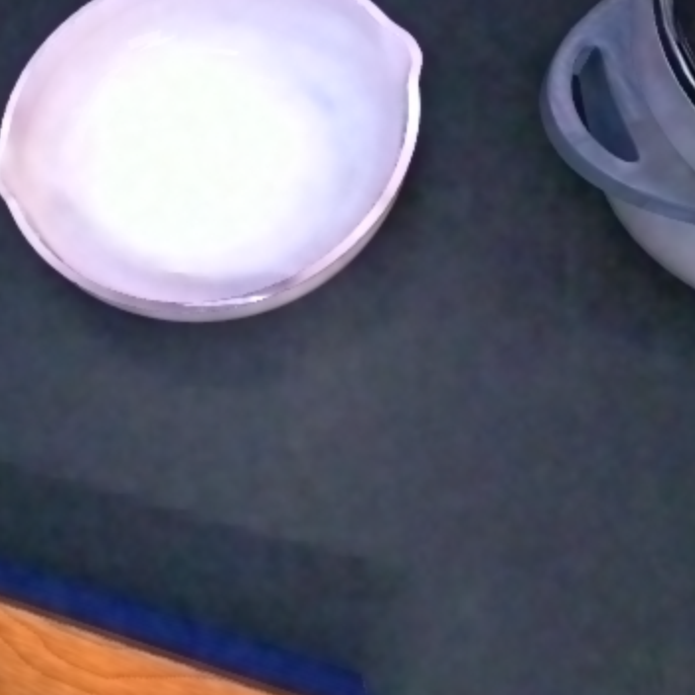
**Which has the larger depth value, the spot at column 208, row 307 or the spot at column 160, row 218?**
spot at column 160, row 218

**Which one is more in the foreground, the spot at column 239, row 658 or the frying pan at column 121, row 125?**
spot at column 239, row 658

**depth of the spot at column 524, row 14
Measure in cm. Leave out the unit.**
21.9

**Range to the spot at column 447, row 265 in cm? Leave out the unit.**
19.7

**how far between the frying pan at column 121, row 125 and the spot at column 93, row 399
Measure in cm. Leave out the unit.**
9.3

